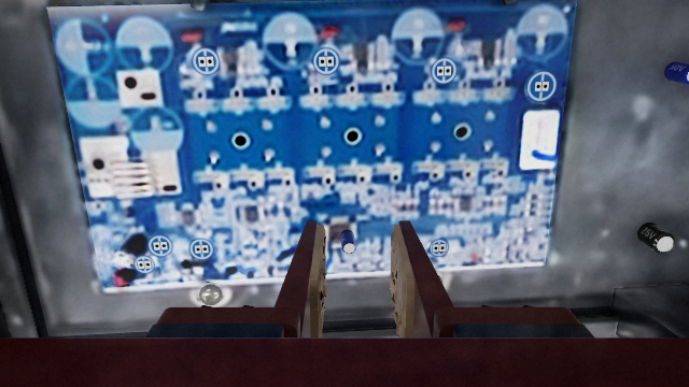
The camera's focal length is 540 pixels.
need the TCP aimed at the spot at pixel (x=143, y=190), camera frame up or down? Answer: up
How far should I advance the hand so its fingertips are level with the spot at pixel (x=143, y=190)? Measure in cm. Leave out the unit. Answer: 1.7
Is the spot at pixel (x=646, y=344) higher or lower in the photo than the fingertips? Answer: Lower
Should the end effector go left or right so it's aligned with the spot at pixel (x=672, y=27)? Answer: right
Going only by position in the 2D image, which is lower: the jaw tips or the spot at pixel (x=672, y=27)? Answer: The jaw tips
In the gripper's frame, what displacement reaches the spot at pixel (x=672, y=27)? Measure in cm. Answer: 10.3 right / 6.9 up / 2.8 forward
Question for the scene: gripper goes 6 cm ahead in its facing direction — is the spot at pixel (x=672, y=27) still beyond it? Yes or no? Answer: No
